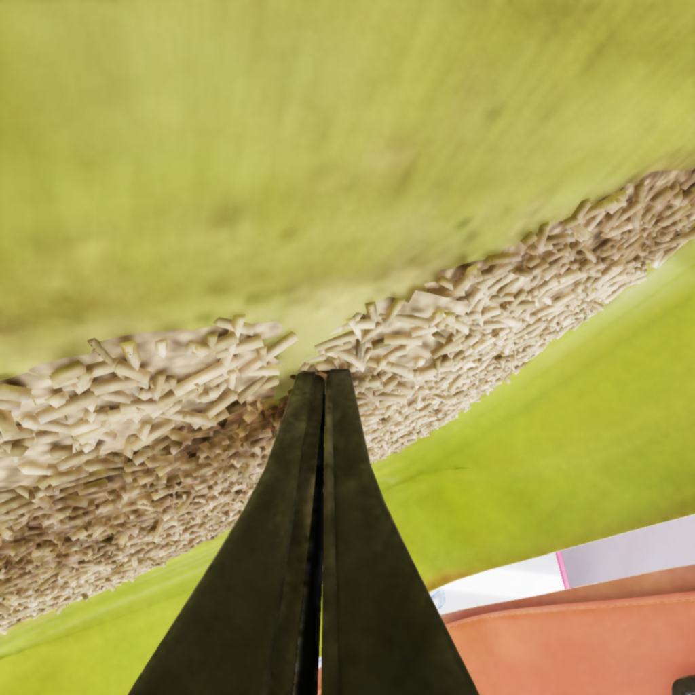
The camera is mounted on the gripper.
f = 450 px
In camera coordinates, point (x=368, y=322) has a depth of 8.5 cm.
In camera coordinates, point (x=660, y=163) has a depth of 8.5 cm.
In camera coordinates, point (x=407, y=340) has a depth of 9.1 cm.
